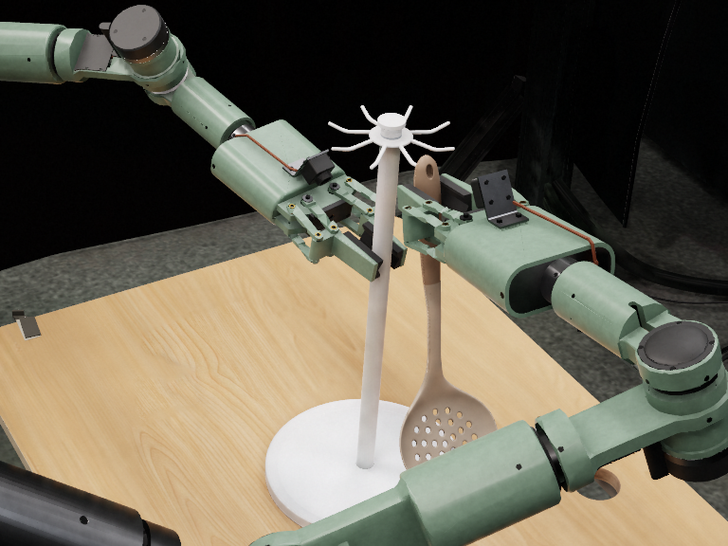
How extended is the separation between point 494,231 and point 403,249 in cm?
24.9

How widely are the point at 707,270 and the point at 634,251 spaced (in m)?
0.151

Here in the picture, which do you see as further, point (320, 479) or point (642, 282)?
point (642, 282)

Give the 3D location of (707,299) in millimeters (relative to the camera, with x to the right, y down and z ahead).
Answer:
(675, 51, 2856)

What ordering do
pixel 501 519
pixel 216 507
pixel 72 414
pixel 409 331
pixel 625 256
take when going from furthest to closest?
pixel 625 256
pixel 409 331
pixel 72 414
pixel 216 507
pixel 501 519

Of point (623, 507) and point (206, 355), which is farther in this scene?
point (206, 355)

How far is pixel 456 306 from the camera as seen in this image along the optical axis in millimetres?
1780

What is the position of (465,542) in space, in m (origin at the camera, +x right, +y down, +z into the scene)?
(0.068, 0.180, 0.972)

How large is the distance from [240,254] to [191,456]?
1.403 metres

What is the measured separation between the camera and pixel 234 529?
4.789ft

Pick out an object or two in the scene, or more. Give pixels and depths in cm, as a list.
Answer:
- white utensil stand (303, 463): 152.6 cm
- brown slotted skimmer spoon (434, 398): 134.9 cm

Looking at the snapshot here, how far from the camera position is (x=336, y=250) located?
1375mm

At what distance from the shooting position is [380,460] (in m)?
1.533

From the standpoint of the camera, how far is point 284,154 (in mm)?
1432

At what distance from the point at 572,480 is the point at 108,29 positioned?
0.735m

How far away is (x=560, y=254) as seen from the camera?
1.084m

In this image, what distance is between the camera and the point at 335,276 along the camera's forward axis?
5.982 ft

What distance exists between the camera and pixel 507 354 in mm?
1707
